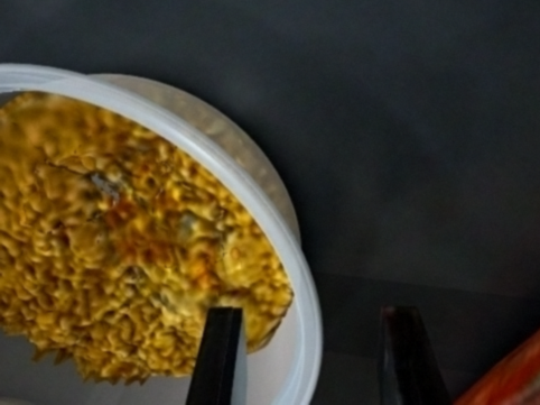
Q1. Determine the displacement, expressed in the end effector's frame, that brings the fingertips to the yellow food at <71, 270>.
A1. Left by 6.8 centimetres, down by 1.3 centimetres and forward by 4.1 centimetres

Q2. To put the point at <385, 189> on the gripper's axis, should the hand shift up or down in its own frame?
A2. Up

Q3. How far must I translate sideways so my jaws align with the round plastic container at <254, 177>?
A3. Left by 1.2 centimetres

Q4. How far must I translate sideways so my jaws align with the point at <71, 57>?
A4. Left by 6.2 centimetres

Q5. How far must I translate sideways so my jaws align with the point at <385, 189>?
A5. Right by 2.1 centimetres

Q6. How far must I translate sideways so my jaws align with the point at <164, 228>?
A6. Left by 4.0 centimetres

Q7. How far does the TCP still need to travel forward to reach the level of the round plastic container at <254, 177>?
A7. About 2.4 centimetres

